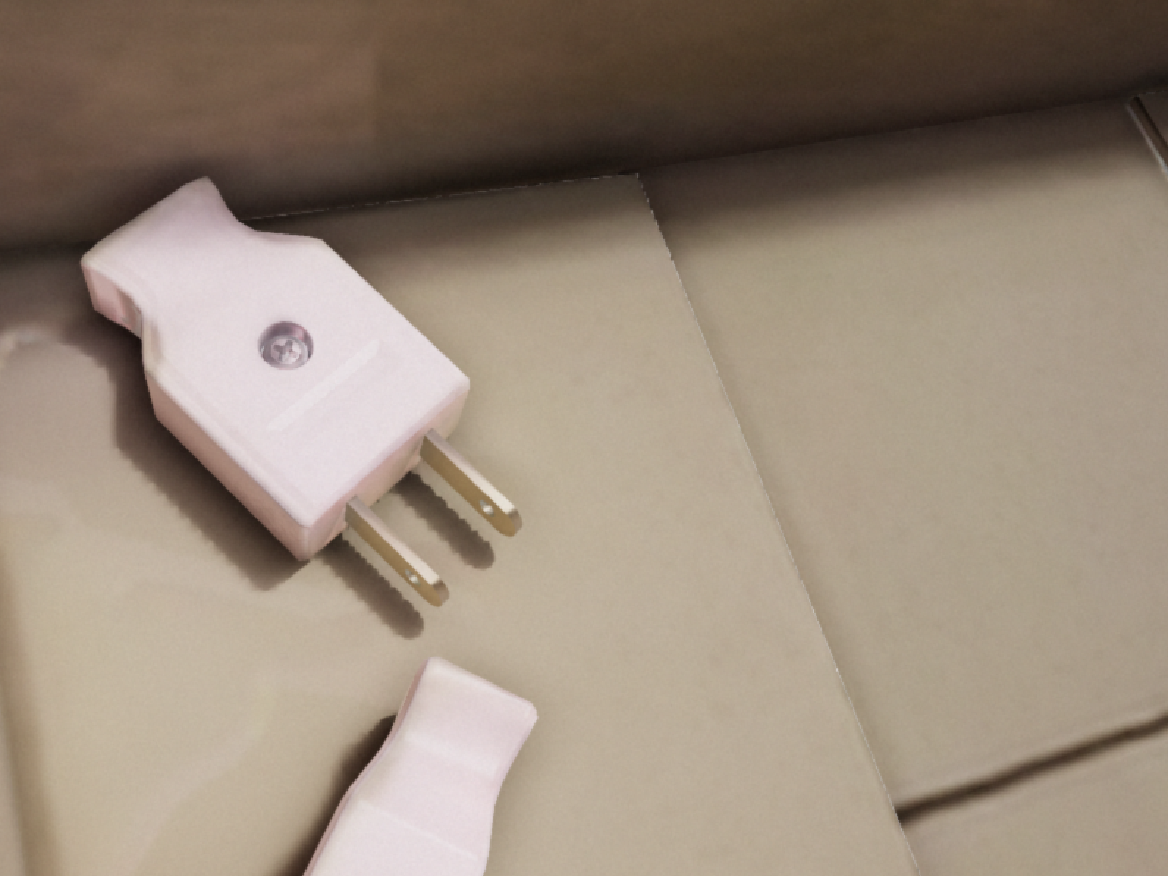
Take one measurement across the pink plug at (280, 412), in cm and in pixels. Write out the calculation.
True size: about 2.9 cm
Edge pixels: (215, 478), (390, 303)
Size in pixels = sqrt((390 - 215)^2 + (478 - 303)^2) = 247 px
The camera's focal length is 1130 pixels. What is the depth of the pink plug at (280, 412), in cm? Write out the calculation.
Depth = focal length * true size / size in pixels = 1130 * 2.9 / 247 = 13.3 cm
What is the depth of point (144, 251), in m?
0.133
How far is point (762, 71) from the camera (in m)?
0.159
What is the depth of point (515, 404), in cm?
15.1
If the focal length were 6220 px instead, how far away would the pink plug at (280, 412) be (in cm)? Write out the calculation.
Depth = focal length * true size / size in pixels = 6220 * 2.9 / 247 = 73.0 cm
